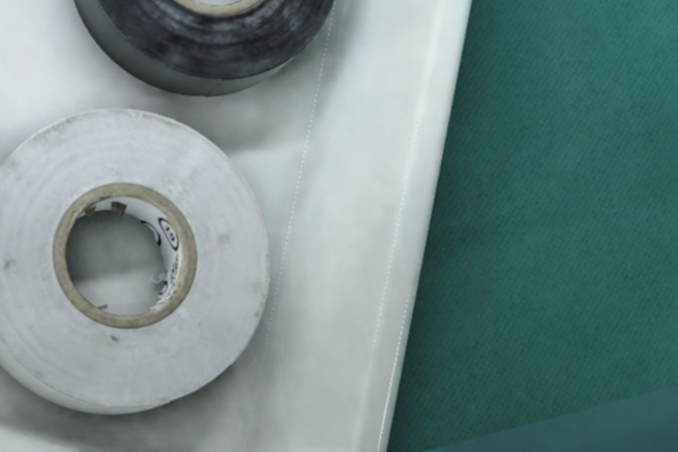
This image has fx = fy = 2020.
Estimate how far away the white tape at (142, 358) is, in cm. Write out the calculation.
Actual size ~ 7.6 cm
Opposite edges: (59, 120), (171, 401)
Apparent size = sqrt((171 - 59)**2 + (401 - 120)**2) = 302 px
Depth = focal length * actual size / apparent size = 2020 * 7.6 / 302 = 50.8 cm
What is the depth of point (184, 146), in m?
0.52
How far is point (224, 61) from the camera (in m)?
0.53
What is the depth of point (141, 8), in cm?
52.1
